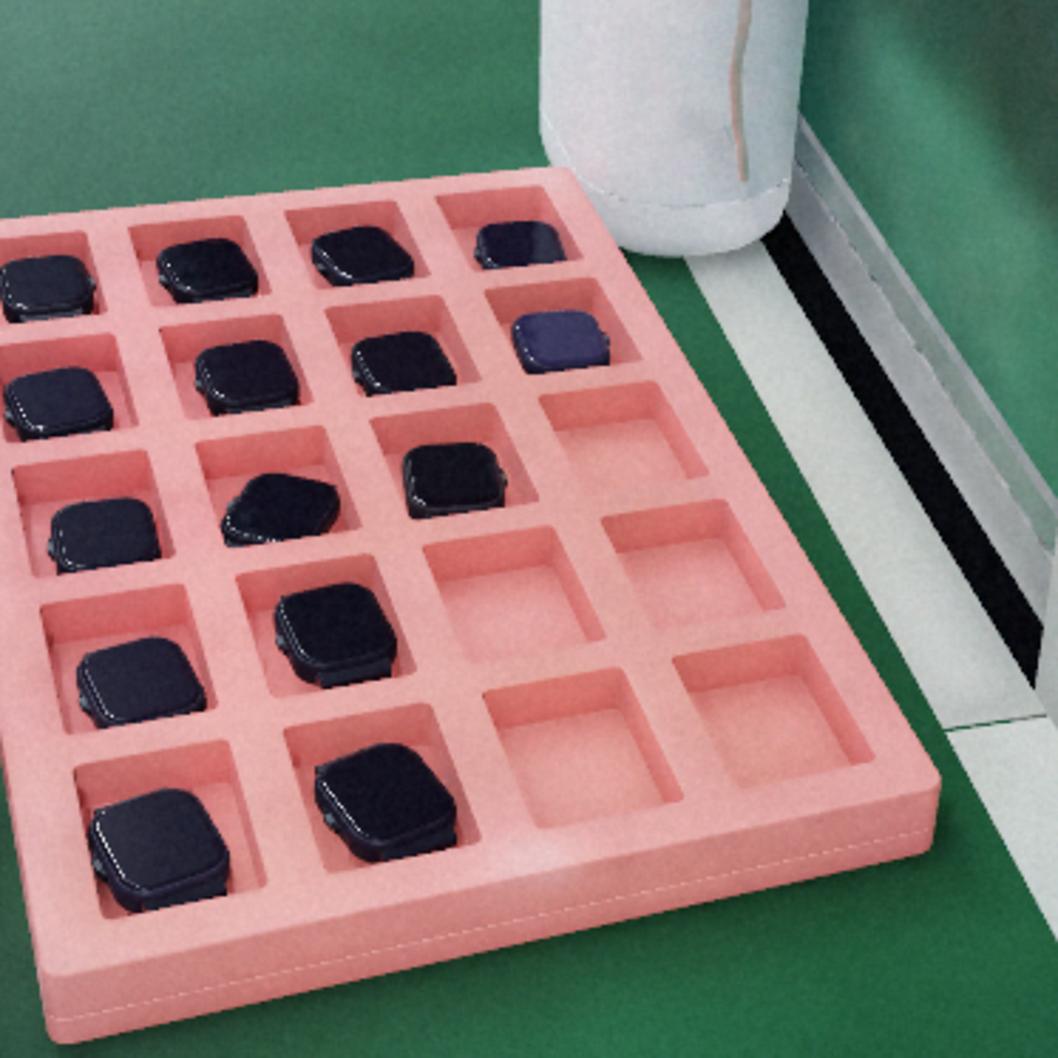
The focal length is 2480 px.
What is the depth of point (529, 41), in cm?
154.7
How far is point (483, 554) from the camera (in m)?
1.066
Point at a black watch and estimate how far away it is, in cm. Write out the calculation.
Position in the image: (392, 784)
Edges: (323, 814), (447, 789)
Size in pixels = sqrt((447 - 323)^2 + (814 - 789)^2) = 126 px
Actual size ≈ 4.7 cm
Distance from the camera = focal length * actual size / size in pixels = 2480 * 4.7 / 126 = 92.5 cm
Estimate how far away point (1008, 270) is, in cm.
110.7
